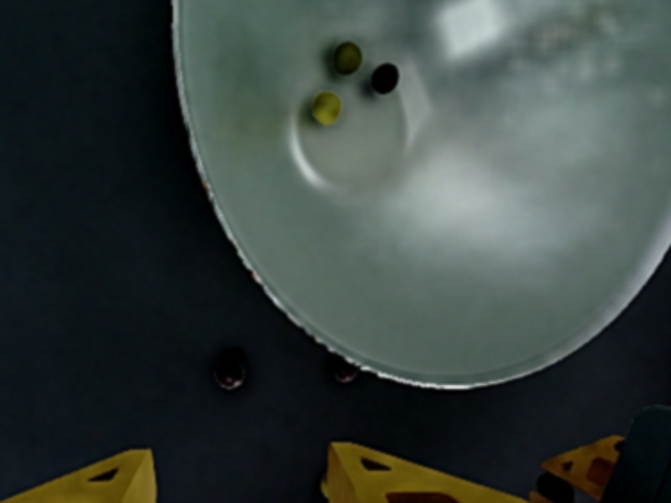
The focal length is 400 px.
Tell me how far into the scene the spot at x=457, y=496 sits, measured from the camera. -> approximately 0.07 metres
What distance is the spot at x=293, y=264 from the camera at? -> approximately 0.17 metres
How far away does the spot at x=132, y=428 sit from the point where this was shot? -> approximately 0.18 metres
